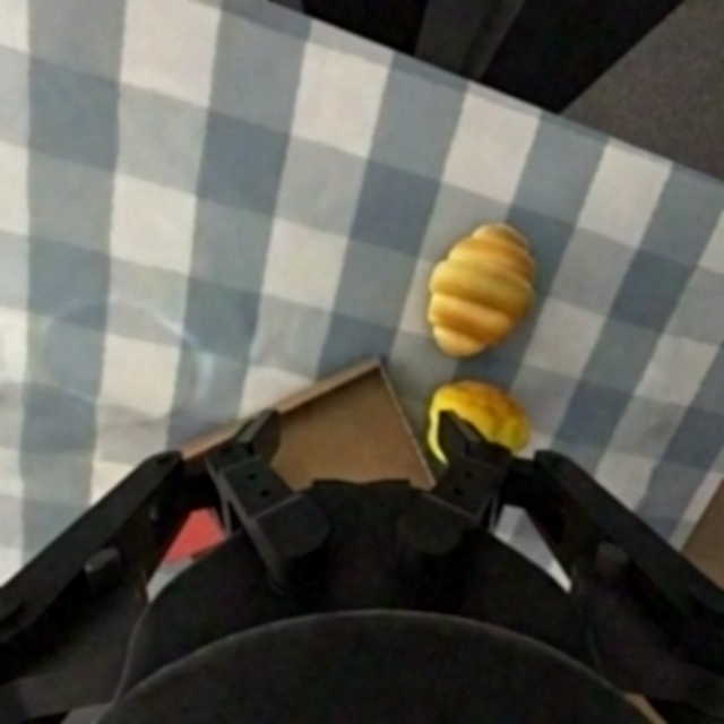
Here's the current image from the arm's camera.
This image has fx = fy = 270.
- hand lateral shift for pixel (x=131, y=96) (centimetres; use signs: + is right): -14.4
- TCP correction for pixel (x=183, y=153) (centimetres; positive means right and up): [-11.6, 16.2]
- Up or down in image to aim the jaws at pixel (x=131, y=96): up
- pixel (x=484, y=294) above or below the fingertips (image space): above
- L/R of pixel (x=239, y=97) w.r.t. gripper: left
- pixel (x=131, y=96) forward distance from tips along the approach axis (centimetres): 6.4
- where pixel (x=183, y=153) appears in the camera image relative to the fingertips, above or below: above
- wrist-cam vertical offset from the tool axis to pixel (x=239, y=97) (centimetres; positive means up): 19.5
